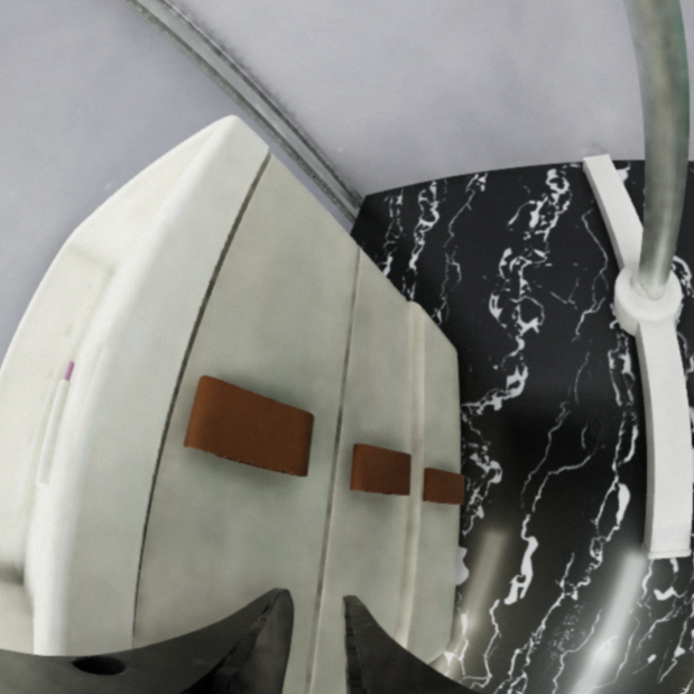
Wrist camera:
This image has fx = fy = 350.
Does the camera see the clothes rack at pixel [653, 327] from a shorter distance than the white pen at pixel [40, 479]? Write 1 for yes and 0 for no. 0
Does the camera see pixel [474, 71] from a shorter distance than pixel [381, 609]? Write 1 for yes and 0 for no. 0
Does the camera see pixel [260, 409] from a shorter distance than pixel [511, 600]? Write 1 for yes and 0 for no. 1
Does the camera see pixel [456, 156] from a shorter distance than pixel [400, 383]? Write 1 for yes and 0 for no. 0
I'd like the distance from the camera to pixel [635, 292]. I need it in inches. 7.7
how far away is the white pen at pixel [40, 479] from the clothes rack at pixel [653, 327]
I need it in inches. 15.4
